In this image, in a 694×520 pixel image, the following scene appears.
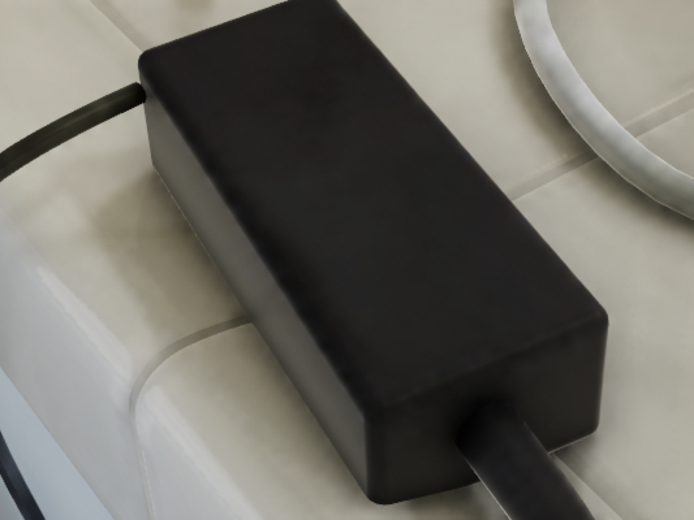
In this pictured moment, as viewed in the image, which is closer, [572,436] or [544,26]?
[572,436]

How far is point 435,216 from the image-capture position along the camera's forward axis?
309 mm

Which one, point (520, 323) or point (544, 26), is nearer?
point (520, 323)

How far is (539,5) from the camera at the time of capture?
38.7 cm

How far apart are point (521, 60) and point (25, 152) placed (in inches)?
4.65

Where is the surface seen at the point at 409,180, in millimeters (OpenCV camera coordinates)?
(11, -15, 316)

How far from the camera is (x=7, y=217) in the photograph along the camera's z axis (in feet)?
1.171

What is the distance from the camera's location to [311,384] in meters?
0.305

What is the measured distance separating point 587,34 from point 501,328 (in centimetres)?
12.5

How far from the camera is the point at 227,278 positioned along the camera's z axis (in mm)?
337

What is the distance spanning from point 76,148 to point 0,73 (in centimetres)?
3.3

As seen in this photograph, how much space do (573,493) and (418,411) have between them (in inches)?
1.10

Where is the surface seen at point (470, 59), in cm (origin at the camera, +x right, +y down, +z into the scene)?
(2.8, -4.5, 39.0)

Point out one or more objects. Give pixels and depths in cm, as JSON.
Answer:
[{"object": "black power adapter", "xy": [408, 337], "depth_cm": 29.0}]

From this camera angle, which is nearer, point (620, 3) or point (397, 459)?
point (397, 459)

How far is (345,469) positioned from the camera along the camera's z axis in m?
0.301

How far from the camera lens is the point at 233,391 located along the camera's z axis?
0.314 metres

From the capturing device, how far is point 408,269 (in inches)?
11.83
